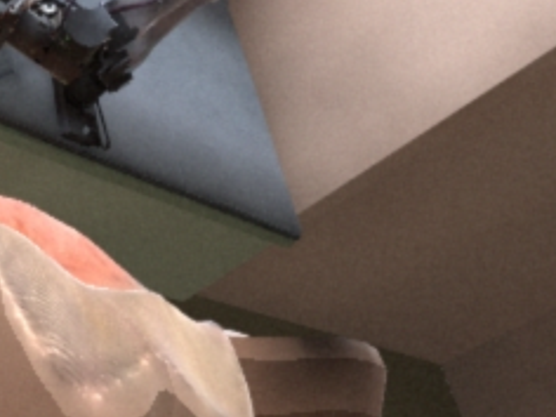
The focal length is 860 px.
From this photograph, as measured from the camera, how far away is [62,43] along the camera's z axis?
109.8 cm

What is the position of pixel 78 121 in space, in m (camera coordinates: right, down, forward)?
(-0.350, -0.151, 1.459)

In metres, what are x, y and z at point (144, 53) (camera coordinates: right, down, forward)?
(-0.226, -0.260, 1.404)

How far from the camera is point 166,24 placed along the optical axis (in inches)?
53.78

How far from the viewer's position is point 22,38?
1125 mm

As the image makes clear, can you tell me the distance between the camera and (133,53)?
1.394 m

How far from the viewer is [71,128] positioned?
4.700 feet

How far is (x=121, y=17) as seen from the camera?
1194 millimetres

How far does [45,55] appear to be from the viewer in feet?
3.732

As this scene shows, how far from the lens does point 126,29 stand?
1.194 m

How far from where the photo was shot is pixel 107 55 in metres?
1.189
